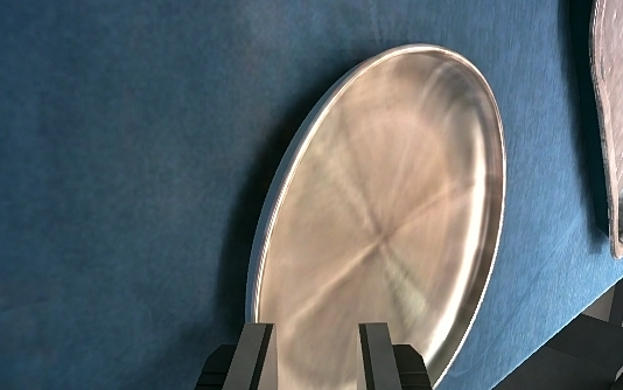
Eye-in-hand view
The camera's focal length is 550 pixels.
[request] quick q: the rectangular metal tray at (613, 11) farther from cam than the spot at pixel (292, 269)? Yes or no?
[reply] Yes
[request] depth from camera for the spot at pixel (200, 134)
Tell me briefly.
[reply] About 13.1 cm.
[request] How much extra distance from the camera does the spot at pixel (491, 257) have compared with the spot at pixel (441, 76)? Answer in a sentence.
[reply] That's about 4.2 cm.
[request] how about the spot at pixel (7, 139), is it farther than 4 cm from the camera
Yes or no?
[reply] Yes
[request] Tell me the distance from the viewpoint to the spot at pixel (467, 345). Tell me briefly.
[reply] 27.0 cm, roughly.
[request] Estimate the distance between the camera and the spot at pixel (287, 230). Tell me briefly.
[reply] Depth: 15.6 cm.
